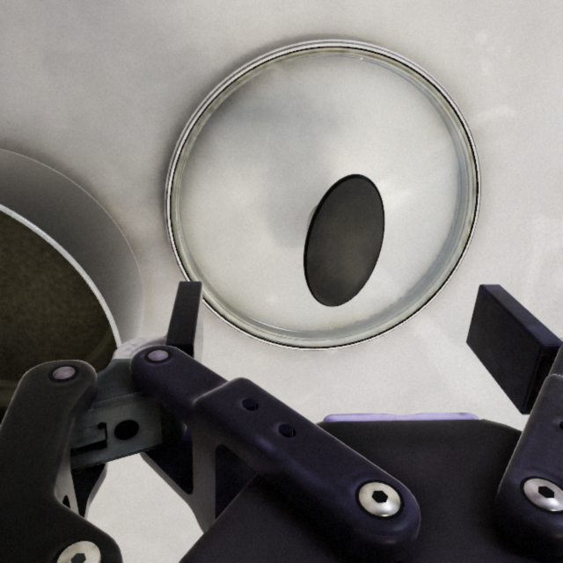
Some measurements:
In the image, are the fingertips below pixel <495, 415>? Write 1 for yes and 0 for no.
0
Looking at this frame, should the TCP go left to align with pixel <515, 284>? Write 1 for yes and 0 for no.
0
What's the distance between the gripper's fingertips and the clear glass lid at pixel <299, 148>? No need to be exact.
0.10 m
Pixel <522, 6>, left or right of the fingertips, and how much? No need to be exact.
Right 0.11 m
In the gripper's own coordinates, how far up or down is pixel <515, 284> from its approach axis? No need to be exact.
Down 0.06 m
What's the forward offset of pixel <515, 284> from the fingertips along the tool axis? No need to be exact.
0.12 m
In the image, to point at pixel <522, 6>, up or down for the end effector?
Up
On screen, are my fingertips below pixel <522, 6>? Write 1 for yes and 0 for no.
1
